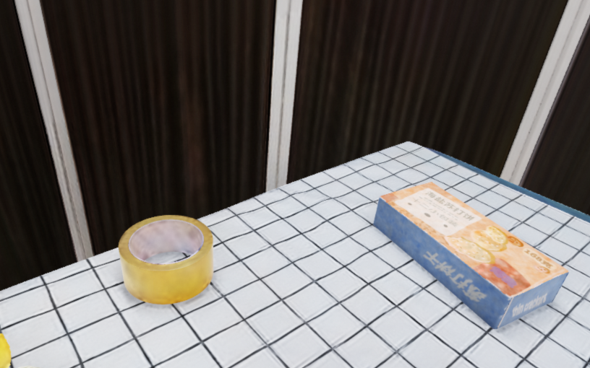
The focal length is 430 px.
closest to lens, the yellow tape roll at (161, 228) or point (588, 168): The yellow tape roll at (161, 228)
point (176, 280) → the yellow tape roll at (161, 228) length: 0.09m
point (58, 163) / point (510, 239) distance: 1.05m
